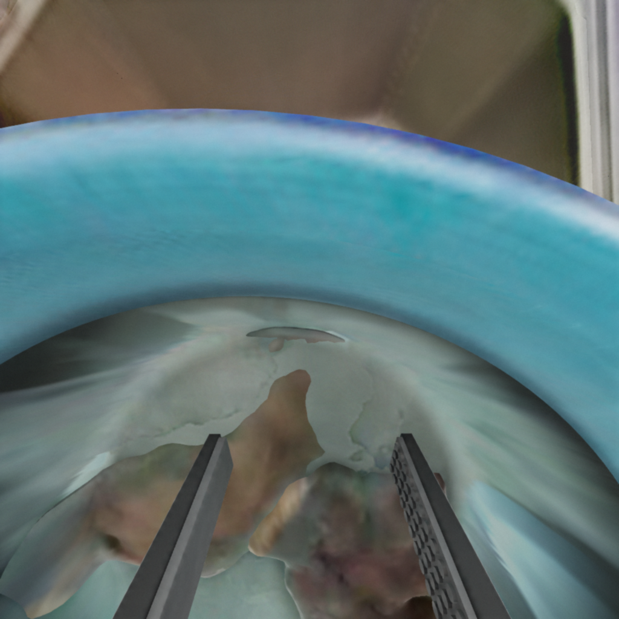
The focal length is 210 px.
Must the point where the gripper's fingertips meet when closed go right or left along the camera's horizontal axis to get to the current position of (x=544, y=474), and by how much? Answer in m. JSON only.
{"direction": "right", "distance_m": 0.092}

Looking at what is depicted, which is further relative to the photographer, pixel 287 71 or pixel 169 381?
pixel 287 71

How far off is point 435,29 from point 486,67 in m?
0.060

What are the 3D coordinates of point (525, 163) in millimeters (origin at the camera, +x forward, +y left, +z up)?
(186, -189, 128)

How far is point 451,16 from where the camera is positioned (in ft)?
0.610

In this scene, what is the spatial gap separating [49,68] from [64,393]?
0.264 metres

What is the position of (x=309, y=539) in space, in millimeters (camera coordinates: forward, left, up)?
(116, 0, -126)

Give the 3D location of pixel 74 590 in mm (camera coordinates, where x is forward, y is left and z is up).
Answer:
(118, 130, -156)

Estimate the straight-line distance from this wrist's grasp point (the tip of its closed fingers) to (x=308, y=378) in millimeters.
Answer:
28

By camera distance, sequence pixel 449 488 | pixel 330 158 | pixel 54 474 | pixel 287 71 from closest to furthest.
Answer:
pixel 330 158
pixel 54 474
pixel 449 488
pixel 287 71

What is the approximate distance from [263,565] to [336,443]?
9.2cm

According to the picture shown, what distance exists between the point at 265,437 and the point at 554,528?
0.443ft

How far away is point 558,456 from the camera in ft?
0.240

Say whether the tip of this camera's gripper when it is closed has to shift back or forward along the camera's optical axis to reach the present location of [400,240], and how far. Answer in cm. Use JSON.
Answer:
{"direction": "back", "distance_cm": 6.7}

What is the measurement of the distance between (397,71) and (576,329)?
34.7cm

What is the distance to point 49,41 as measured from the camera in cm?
16.2

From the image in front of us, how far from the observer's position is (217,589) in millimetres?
134

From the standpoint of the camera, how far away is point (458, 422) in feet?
0.380

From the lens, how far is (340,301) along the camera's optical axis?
0.067 metres

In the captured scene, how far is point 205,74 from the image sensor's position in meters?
0.223

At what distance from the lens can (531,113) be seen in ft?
0.581

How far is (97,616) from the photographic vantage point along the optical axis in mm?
122

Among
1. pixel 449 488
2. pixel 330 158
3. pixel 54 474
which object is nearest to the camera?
pixel 330 158

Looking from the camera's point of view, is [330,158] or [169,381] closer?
[330,158]

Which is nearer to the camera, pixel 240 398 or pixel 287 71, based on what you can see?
pixel 240 398

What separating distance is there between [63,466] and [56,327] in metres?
0.106

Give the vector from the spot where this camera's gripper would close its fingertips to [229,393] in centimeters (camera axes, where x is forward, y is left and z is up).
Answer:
(2.3, 4.8, 0.7)
